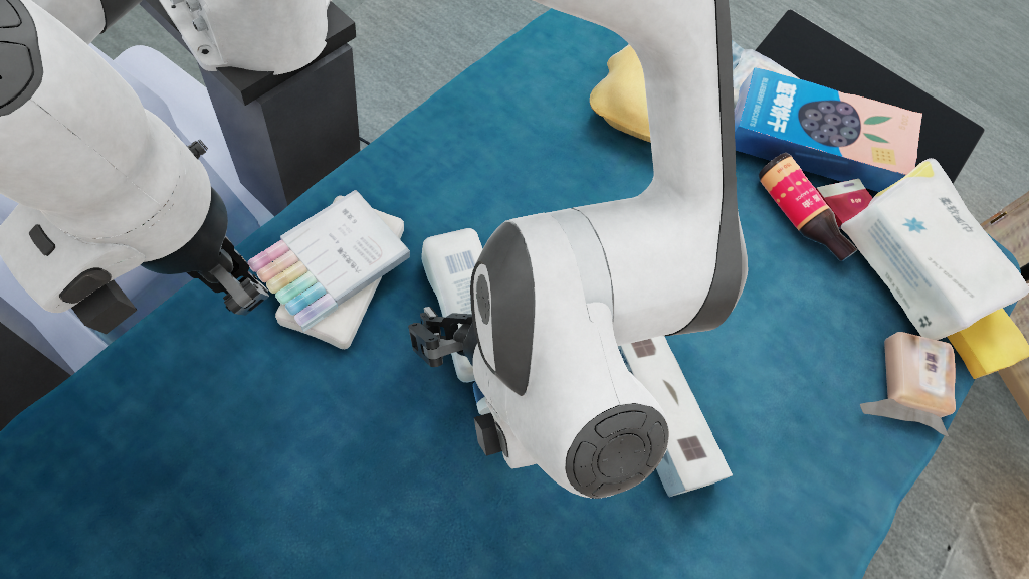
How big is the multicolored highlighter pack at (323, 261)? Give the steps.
Physical span ≈ 13.5 cm
Edge pixels: (276, 296), (382, 220)
Span in the image = √((382 - 276)² + (296 - 220)²) = 130 px
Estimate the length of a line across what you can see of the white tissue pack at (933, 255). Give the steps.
Physical span ≈ 17.5 cm
Edge pixels: (884, 189), (980, 318)
Span in the image = √((980 - 884)² + (318 - 189)²) = 161 px
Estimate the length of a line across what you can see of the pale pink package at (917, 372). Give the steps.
Physical span ≈ 10.1 cm
Edge pixels: (904, 420), (927, 337)
Span in the image = √((927 - 904)² + (420 - 337)²) = 86 px
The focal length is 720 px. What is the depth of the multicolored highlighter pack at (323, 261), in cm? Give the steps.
Depth = focal length × physical span / span in the image = 720 × 13.5 / 130 = 74.8 cm
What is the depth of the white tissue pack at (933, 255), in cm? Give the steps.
Depth = focal length × physical span / span in the image = 720 × 17.5 / 161 = 78.3 cm
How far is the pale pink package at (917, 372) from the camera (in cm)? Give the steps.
Depth = focal length × physical span / span in the image = 720 × 10.1 / 86 = 84.6 cm
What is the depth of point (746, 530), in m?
0.719
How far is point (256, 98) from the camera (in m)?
0.850
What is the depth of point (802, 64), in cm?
161.6
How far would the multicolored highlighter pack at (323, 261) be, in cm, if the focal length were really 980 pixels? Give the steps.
Depth = focal length × physical span / span in the image = 980 × 13.5 / 130 = 101.8 cm
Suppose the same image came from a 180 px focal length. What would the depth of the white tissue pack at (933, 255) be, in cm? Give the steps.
Depth = focal length × physical span / span in the image = 180 × 17.5 / 161 = 19.6 cm
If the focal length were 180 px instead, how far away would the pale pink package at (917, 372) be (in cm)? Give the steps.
Depth = focal length × physical span / span in the image = 180 × 10.1 / 86 = 21.1 cm
